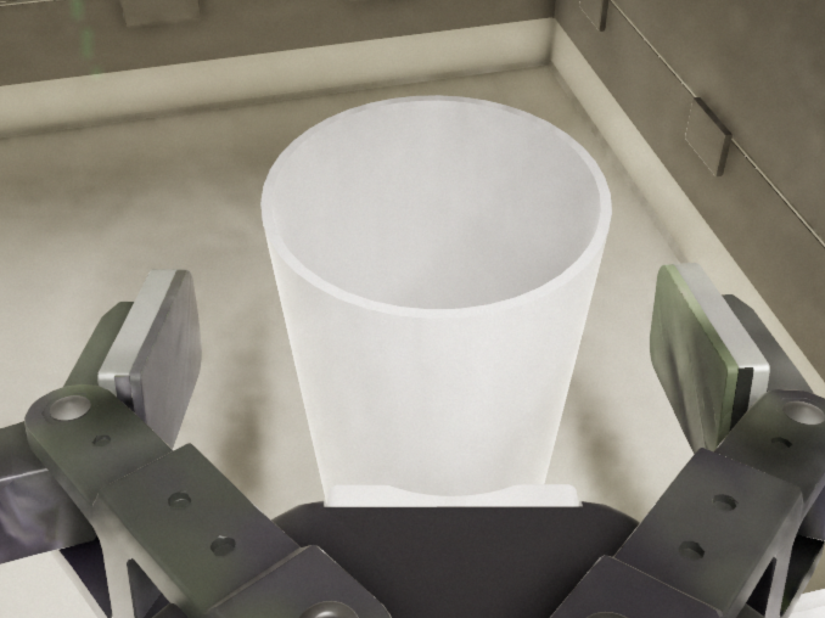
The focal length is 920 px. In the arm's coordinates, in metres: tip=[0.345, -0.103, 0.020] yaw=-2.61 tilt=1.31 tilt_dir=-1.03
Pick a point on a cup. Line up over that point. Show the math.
Cup: pixel (500, 245)
Going straight down, the gripper lands at: (425, 522)
Gap right in the picture ≈ 0.018 m
Gap up in the picture ≈ 0.027 m
Picture right, in the arm's axes = (cos(yaw), sin(yaw)) = (cos(-2.61), sin(-2.61)) = (-0.862, -0.507)
Picture up, in the arm's axes = (-sin(yaw), cos(yaw)) = (0.507, -0.862)
Move = gap right · picture right + gap up · picture up = 0.018 · (-0.862, -0.507) + 0.027 · (0.507, -0.862) = (-0.002, -0.032) m
Target = tip + move = (0.345, -0.103) + (-0.002, -0.032) = (0.343, -0.135) m
Distance to move = √((-0.002)² + (-0.032)²) = 0.032 m
Lined up before moving (within 0.02 m)? 0.032 ≥ 0.02, so no
